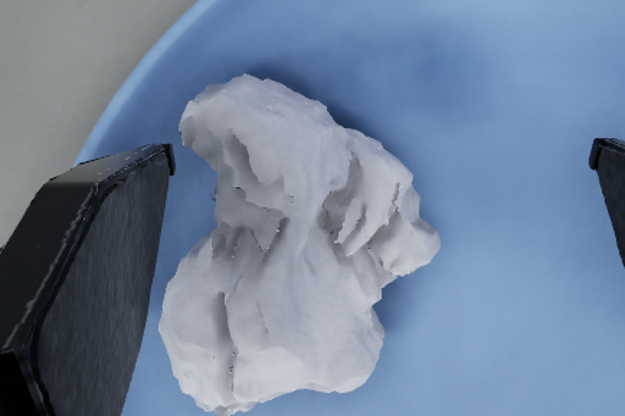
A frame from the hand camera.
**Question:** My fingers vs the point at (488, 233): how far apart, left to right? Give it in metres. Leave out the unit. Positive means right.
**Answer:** 0.025

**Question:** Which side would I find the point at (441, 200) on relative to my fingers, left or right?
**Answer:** right

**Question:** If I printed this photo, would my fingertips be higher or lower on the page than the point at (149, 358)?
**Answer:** higher

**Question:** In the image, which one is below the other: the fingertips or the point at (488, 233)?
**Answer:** the point at (488, 233)

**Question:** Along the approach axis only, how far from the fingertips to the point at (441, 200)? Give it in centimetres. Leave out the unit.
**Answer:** 2.0

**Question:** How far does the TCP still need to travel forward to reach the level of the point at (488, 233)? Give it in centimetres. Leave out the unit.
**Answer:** 1.5

